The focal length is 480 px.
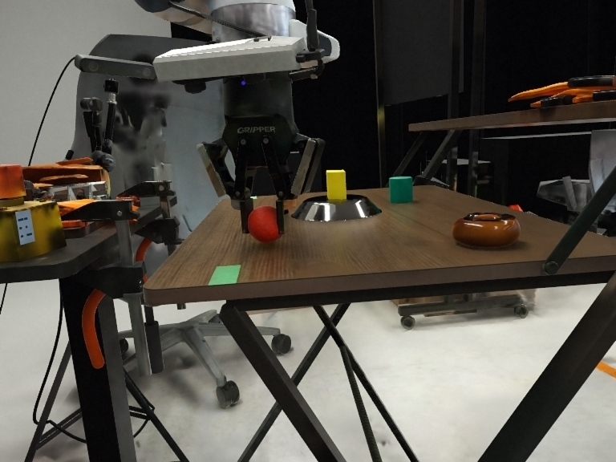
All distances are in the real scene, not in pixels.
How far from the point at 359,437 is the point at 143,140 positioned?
1.00m

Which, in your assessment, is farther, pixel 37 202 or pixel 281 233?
pixel 37 202

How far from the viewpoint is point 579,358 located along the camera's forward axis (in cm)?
40.5

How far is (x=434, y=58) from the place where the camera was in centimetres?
201.5

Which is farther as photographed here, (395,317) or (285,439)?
(395,317)

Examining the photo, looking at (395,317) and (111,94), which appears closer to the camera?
(111,94)

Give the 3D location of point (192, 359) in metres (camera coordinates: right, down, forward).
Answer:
(-0.448, 0.502, 1.877)

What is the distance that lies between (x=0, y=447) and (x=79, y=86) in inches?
41.42

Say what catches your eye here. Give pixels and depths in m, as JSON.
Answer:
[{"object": "silver pan", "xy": [304, 212], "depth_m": 0.697}, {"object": "clamp", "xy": [109, 281], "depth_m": 0.653}, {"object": "yellow block", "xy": [332, 180], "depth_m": 0.705}, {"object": "red rounded toy", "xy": [259, 219], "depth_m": 0.518}]

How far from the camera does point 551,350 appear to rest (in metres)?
1.77

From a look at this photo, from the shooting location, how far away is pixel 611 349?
1757 millimetres

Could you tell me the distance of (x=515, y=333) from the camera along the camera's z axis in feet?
6.37

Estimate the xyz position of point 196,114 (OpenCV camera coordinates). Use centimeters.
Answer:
(-31.6, -33.2, 137.0)

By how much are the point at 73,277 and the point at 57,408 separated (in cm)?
117.9

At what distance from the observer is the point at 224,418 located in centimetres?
146.7

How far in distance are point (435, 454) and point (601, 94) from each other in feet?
3.54

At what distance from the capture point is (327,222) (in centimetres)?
66.2

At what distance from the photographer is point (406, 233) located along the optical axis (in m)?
0.56
